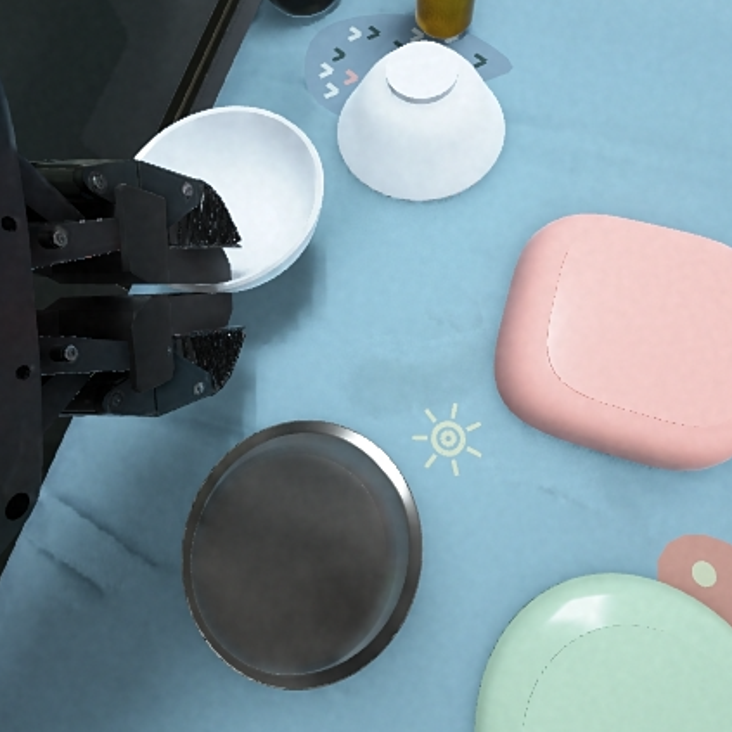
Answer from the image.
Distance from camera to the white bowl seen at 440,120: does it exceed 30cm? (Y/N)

N

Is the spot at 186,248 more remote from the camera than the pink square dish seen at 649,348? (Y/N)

N

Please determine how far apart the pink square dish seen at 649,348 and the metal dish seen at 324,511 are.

17.3cm

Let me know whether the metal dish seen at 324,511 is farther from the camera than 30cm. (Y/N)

N

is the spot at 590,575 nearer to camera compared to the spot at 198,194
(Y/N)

N

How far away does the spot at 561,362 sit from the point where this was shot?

18.8cm

